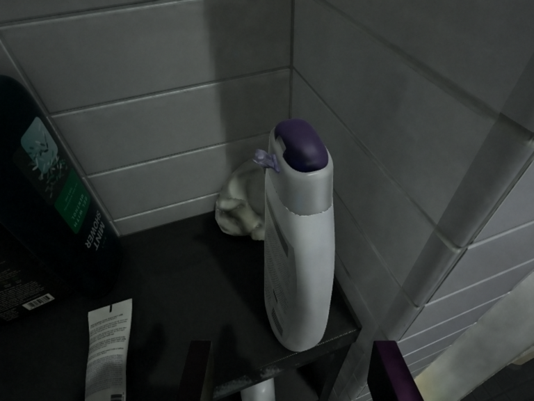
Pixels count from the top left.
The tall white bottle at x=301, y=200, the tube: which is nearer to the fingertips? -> the tall white bottle
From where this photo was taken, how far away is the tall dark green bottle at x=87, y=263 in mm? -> 318 millimetres
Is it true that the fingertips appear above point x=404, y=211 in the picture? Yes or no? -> no
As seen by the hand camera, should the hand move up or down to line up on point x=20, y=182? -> up
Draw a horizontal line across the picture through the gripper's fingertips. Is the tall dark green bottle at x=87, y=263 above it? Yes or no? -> yes
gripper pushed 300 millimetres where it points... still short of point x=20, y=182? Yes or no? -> no
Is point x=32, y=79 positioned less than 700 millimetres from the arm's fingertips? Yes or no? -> yes
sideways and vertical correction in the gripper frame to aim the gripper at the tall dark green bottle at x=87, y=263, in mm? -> left: 183 millimetres / down: 82 millimetres
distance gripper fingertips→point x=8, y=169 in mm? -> 225 millimetres
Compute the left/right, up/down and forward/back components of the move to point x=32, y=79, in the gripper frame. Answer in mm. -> left: 200 millimetres / up: 84 millimetres / forward: 193 millimetres
